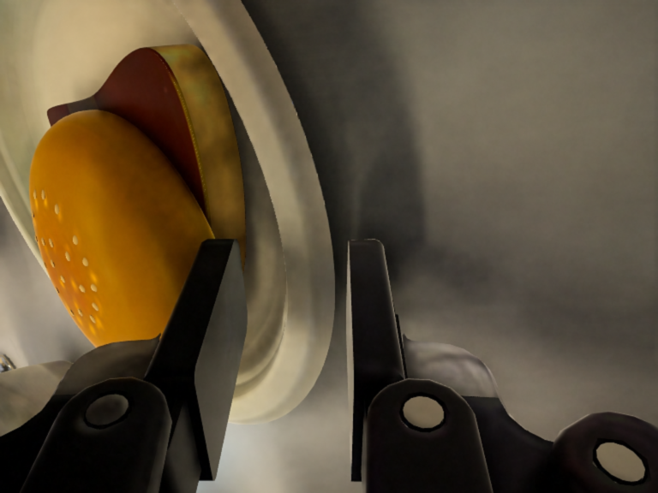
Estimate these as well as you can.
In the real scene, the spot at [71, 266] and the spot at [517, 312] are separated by ten centimetres, point to point.
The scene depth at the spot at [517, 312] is nine centimetres.
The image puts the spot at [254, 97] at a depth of eight centimetres.
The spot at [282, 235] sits nine centimetres from the camera.
